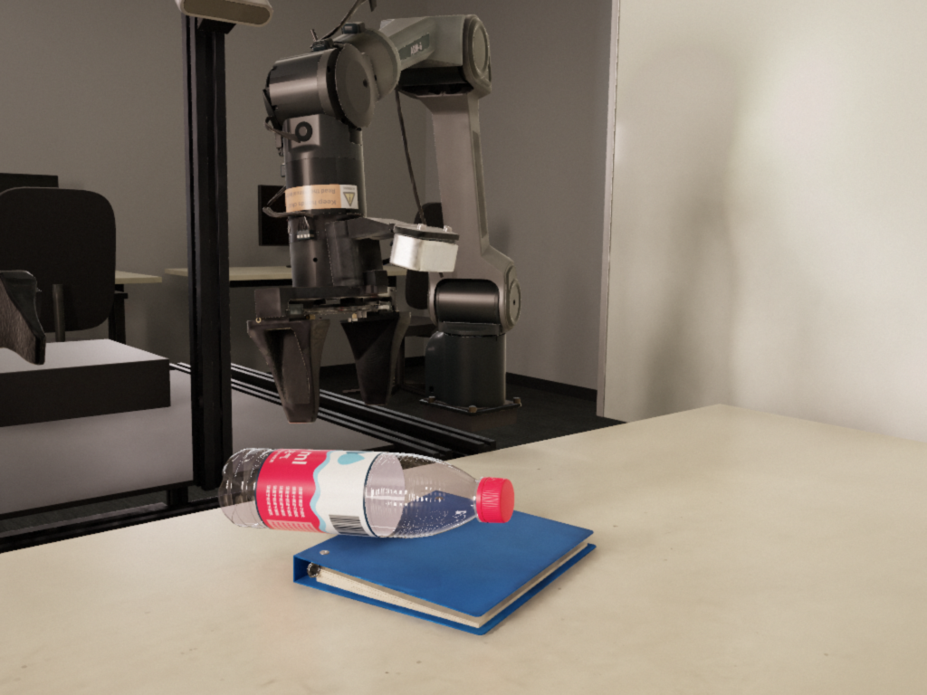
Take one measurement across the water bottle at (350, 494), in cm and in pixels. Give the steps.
Actual size ~ 6.1 cm
Endpoints: (349, 534), (352, 450)
Size in pixels = sqrt((352 - 349)**2 + (534 - 450)**2) = 84 px
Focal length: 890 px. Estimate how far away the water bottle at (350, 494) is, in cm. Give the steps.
Depth = focal length * actual size / size in pixels = 890 * 6.1 / 84 = 64.6 cm
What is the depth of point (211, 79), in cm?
84.1
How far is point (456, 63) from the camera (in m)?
0.812
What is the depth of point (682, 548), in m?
0.714
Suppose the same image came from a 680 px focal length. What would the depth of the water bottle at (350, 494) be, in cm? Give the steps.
Depth = focal length * actual size / size in pixels = 680 * 6.1 / 84 = 49.4 cm
